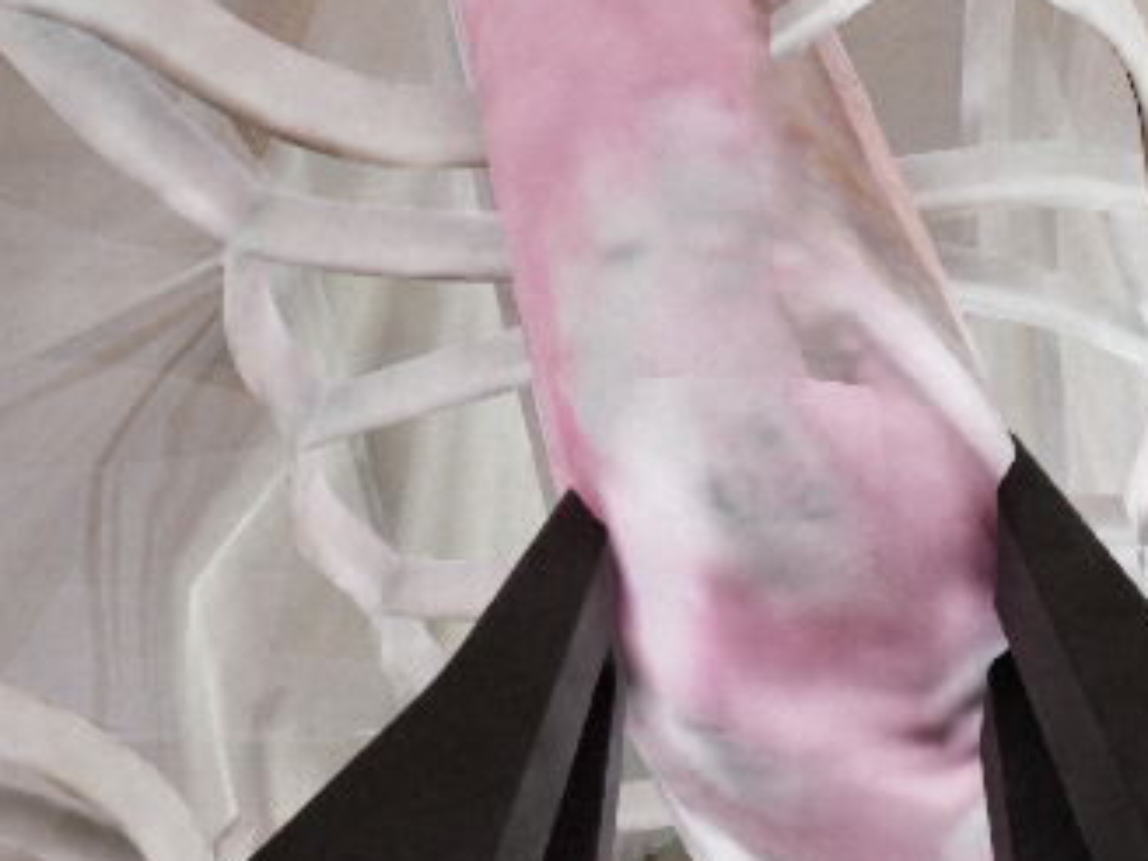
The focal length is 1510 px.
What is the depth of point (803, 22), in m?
0.13
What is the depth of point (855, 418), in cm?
10.7
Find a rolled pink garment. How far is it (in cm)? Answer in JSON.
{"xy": [796, 495], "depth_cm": 10.7}
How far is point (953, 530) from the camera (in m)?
0.11
